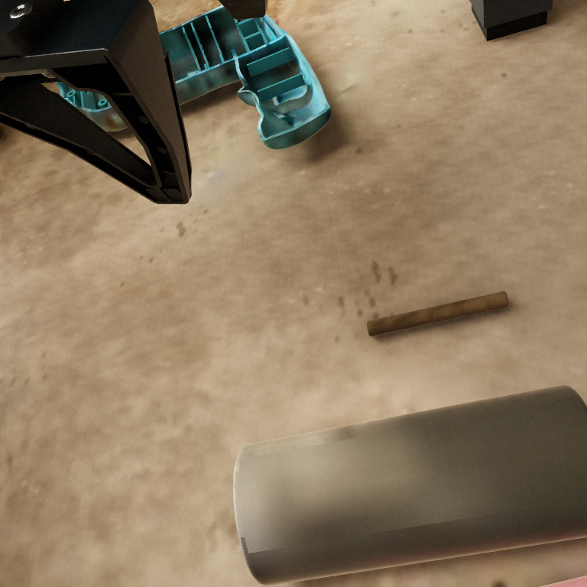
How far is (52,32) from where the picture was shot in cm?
14.1

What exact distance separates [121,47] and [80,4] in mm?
21

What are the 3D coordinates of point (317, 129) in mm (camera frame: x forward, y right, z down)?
(369, 14, -96)

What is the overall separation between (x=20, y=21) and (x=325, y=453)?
0.160 meters

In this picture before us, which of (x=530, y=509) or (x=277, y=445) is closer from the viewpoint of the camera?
(x=530, y=509)

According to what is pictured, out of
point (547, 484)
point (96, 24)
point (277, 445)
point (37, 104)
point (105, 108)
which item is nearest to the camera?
point (96, 24)

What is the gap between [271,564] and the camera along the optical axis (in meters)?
0.216

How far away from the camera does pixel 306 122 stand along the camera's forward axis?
0.361 metres

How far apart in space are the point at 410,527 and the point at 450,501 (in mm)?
16

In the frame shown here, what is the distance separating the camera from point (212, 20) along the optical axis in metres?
0.465

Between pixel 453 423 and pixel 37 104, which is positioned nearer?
pixel 37 104

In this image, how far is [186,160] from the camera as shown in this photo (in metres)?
0.197

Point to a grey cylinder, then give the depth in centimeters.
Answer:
[300, 502], 21.4 centimeters

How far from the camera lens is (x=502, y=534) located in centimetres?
20.6

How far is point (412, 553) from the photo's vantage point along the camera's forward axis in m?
0.212

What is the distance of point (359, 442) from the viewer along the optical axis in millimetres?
222

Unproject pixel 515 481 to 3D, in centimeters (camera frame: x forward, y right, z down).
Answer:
(20.2, 7.1, 6.1)

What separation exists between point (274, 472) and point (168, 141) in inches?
4.68
